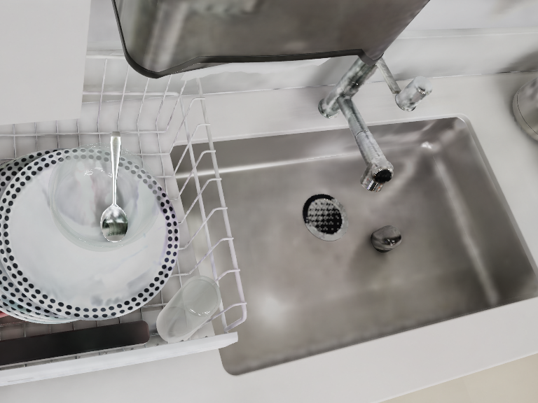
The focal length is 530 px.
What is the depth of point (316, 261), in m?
1.114
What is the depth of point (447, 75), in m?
1.223
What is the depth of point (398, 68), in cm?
113.2
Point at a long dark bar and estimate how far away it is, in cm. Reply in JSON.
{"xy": [29, 350], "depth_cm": 73.8}
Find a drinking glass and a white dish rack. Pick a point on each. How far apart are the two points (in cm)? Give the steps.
Drinking glass: at (178, 313), depth: about 70.3 cm
White dish rack: at (38, 372), depth: about 64.2 cm
Offset in the image plane: about 17.8 cm
Depth offset = 70.3 - 64.2 = 6.1 cm
Distance = sqrt(offset in the image plane^2 + depth offset^2) = sqrt(17.8^2 + 6.1^2) = 18.8 cm
